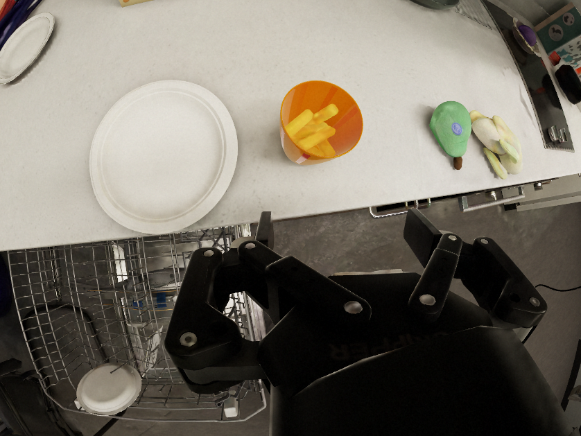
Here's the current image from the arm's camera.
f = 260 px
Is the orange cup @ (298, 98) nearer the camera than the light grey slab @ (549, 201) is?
yes
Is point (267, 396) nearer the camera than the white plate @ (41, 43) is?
no
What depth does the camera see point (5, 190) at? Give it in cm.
21.4 cm
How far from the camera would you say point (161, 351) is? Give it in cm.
84.3 cm
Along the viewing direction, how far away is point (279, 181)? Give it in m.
0.287 m
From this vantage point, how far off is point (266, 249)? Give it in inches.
4.4 in
